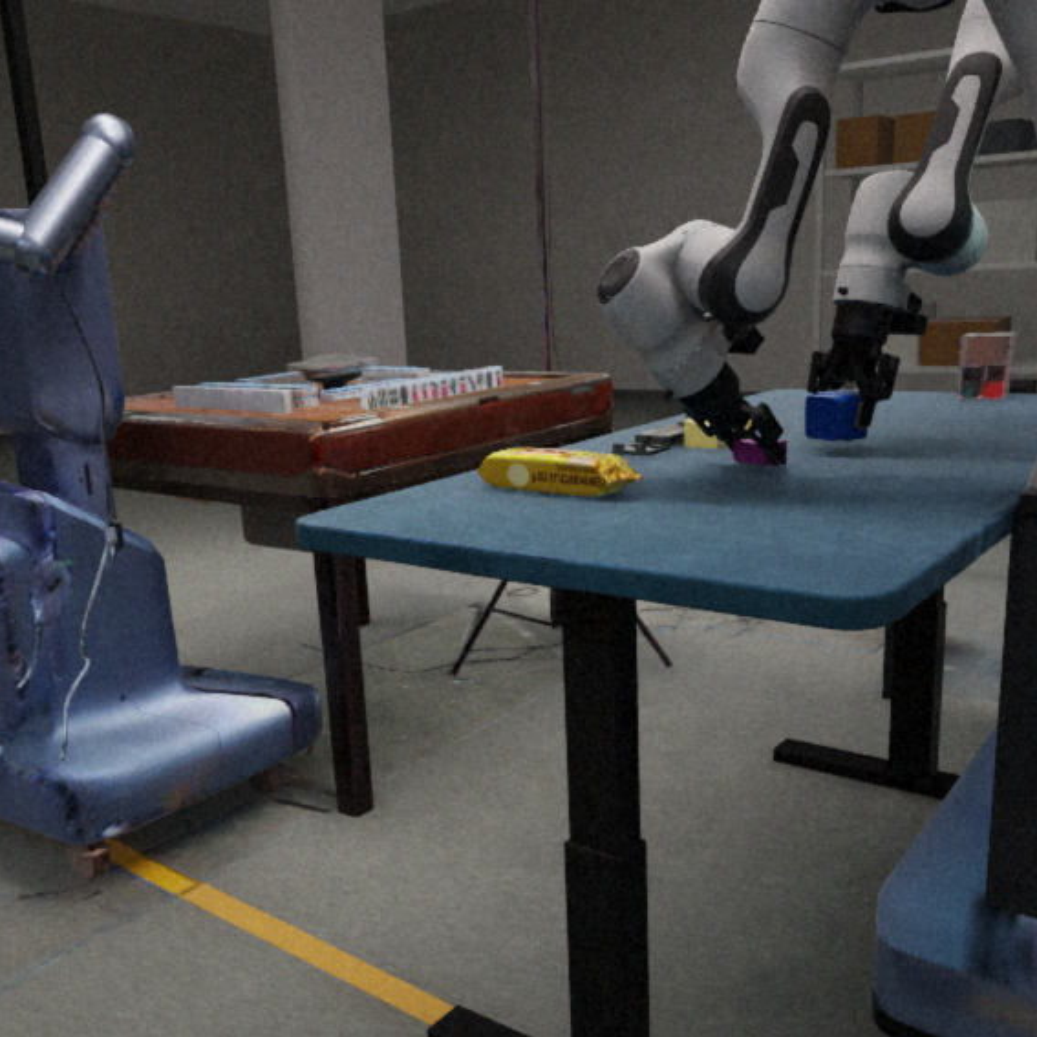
Question: how far away is the blue toy block at [831, 412] from the yellow snack package at [531, 470]
[A] 19 cm [B] 12 cm [C] 29 cm [D] 44 cm
Answer: D

Question: Looking at the picture, what's the actual width of the yellow snack package?
[A] 6 cm [B] 3 cm
Answer: A

Question: Before I pick it up, is the clear plastic box at [975, 375] wider than 4 cm?
[A] Yes [B] No
Answer: A

Question: Find the depth of the yellow snack package.
[A] 144 cm [B] 35 cm [C] 56 cm [D] 90 cm
Answer: A

